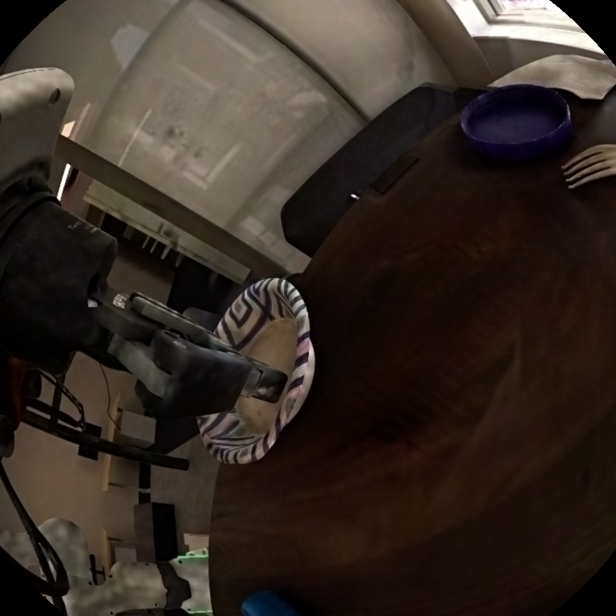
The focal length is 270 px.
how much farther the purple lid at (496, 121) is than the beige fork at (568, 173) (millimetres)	52
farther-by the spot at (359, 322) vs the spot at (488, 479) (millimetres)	95
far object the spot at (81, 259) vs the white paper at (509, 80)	white paper at (509, 80)
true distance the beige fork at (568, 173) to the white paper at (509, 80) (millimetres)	154
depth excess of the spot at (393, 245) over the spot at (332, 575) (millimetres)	82
